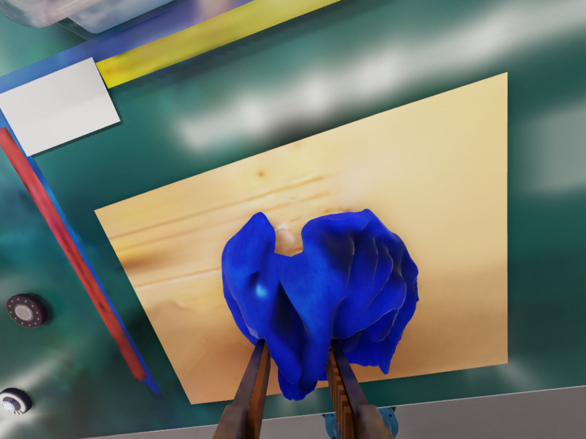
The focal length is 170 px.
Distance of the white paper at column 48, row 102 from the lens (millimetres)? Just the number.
142

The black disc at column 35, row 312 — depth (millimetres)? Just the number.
187

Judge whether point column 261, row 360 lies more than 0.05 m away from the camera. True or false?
True.

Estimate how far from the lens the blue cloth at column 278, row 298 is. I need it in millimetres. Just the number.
106

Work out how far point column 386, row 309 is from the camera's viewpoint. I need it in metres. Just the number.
0.10

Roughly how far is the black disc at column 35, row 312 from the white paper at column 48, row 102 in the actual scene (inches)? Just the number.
9

